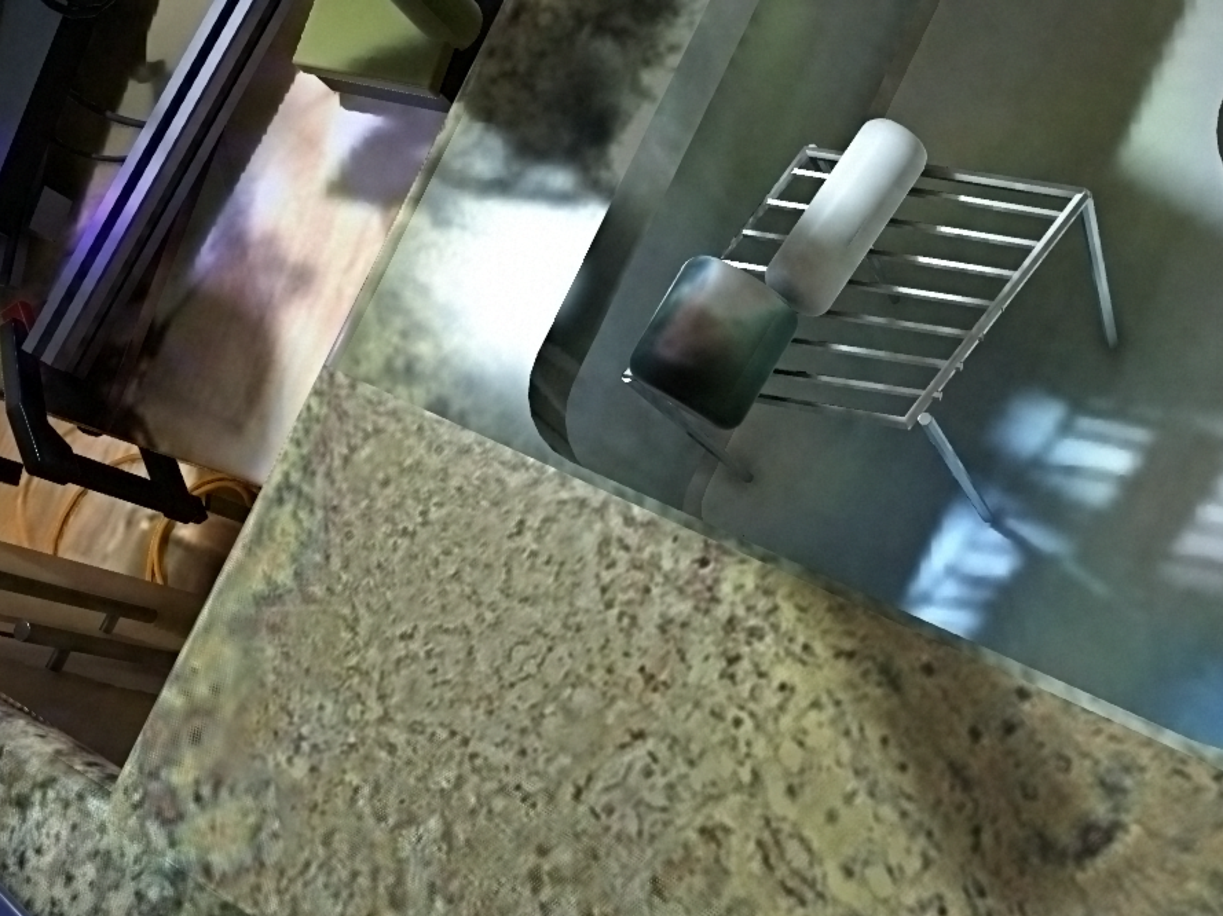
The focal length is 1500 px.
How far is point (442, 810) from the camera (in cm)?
58.0
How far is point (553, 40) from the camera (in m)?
0.64
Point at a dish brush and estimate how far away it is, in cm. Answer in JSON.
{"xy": [744, 337], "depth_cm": 56.9}
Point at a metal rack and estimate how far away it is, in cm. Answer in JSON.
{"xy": [1053, 234], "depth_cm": 58.4}
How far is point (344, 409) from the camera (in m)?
0.63
